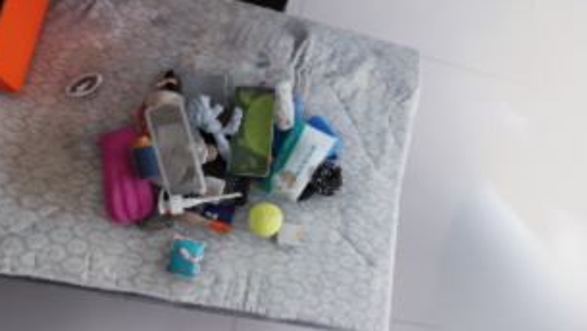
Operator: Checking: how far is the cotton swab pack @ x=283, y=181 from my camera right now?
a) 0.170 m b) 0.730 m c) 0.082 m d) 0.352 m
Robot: b
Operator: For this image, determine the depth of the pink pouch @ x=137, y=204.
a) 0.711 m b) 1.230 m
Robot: a
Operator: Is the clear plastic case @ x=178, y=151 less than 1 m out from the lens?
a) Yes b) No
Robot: a
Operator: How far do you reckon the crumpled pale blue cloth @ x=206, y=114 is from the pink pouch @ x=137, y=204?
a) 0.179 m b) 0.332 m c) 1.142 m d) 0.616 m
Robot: a
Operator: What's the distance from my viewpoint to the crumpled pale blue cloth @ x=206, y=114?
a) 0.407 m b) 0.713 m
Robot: b
